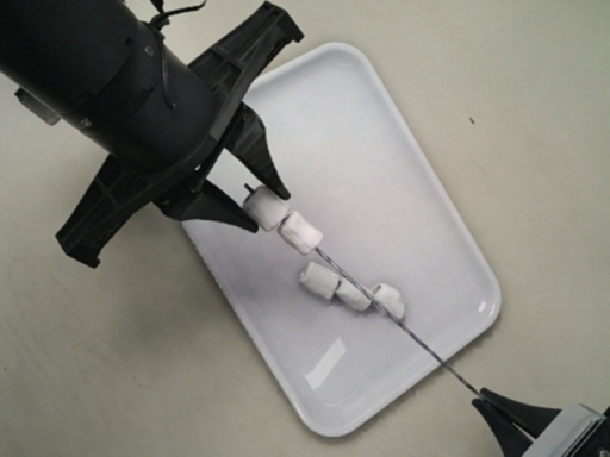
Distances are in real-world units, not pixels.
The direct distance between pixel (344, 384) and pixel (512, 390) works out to 148 millimetres.
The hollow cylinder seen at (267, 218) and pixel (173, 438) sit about 175 millimetres from each other.
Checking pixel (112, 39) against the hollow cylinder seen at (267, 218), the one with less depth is pixel (112, 39).
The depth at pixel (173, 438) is 432 millimetres.
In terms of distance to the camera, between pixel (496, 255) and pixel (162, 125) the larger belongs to pixel (496, 255).
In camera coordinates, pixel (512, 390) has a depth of 512 millimetres.
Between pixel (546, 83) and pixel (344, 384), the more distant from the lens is pixel (546, 83).
